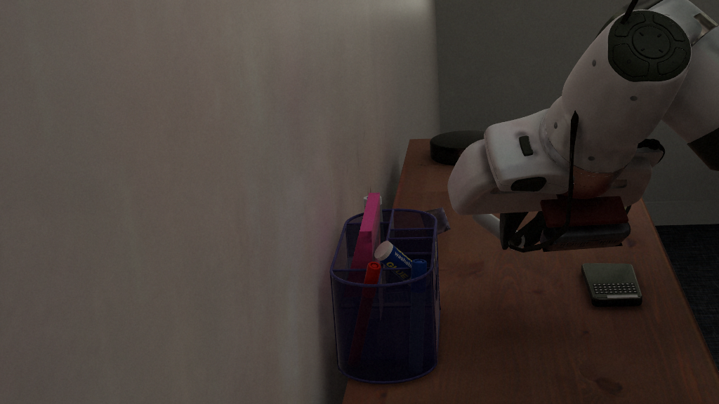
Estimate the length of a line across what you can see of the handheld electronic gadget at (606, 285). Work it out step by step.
Actual size ≈ 5.9 cm
Endpoints: (585, 285), (638, 285)
Size in the image = 638 - 585 = 53 px
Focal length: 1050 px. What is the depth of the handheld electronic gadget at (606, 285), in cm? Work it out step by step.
Depth = focal length × actual size / size in the image = 1050 × 5.9 / 53 = 116.9 cm
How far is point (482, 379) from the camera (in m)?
1.02
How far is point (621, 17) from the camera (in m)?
0.87
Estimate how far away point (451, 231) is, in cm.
141.9
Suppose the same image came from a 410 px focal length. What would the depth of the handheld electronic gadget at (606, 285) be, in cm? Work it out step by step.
Depth = focal length × actual size / size in the image = 410 × 5.9 / 53 = 45.6 cm
